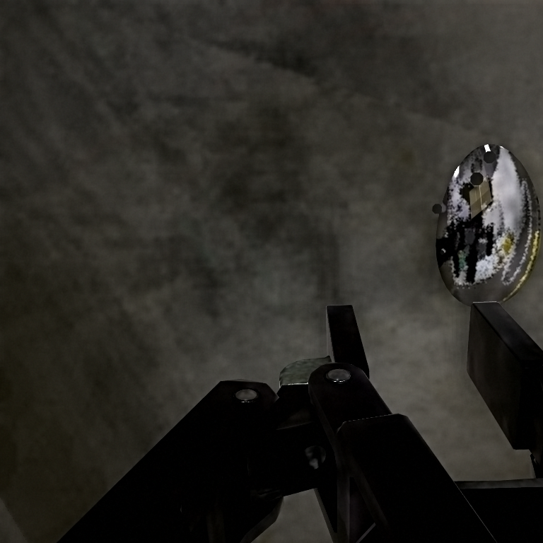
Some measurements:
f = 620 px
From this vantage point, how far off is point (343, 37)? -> 16.3 centimetres
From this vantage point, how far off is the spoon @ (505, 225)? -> 17.5 centimetres
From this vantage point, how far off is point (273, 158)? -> 17.4 centimetres
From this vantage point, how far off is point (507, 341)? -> 14.0 centimetres
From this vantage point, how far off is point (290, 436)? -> 11.6 centimetres
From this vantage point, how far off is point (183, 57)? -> 16.5 centimetres
